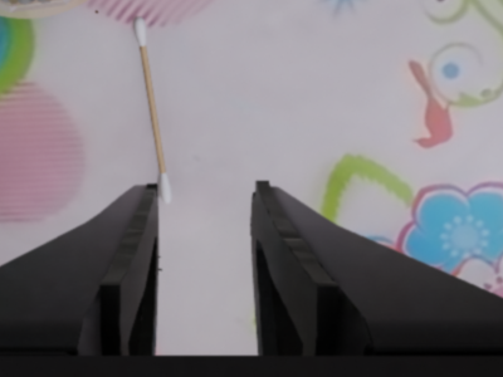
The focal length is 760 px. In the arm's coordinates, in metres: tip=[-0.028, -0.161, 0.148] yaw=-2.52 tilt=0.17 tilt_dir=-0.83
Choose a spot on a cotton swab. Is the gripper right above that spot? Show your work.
Cotton swab: at (142, 33)
Spot straight below the gripper: (204, 79)
Offset right in the image ≈ -0.021 m
Offset up in the image ≈ 0.016 m
Image right, in the arm's axes = (cos(yaw), sin(yaw)) = (cos(-2.52), sin(-2.52)) = (-0.813, -0.582)
Image up, in the arm's axes = (-sin(yaw), cos(yaw)) = (0.582, -0.813)
Move = offset right × image right + offset up × image up = -0.021 × (-0.813, -0.582) + 0.016 × (0.582, -0.813) = (0.026, -0.001) m
Goal = tip + move = (-0.028, -0.161) + (0.026, -0.001) = (-0.002, -0.162) m
Length of the move = √(0.026² + (-0.001)²) = 0.026 m
Lined up (within 0.02 m)? 0.026 ≥ 0.02, so no
